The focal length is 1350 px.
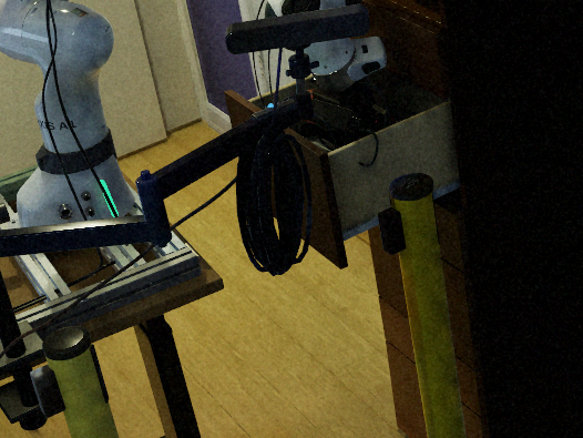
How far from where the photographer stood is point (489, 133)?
2388 millimetres

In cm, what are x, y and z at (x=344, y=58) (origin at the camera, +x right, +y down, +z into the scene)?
(9.0, -27.3, 231.6)

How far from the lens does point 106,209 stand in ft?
7.579

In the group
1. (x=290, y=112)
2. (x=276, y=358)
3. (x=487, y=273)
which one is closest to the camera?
(x=290, y=112)

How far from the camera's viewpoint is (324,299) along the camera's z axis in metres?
3.606

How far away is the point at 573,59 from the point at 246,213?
0.958 m

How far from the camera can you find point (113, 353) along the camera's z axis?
140.19 inches

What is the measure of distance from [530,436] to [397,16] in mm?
940

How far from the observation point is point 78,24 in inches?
83.11

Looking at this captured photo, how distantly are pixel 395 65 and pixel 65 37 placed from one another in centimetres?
62.2

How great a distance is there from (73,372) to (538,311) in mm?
1146

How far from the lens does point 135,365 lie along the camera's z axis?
349.6 centimetres

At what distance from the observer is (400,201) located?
1965mm

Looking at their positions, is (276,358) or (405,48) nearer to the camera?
(405,48)

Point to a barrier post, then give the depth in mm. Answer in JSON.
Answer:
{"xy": [436, 383], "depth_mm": 2127}

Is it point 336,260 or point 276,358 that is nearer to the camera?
point 336,260

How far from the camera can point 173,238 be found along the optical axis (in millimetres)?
2246

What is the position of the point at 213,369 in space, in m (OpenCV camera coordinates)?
(-0.198, 0.382, 3.421)
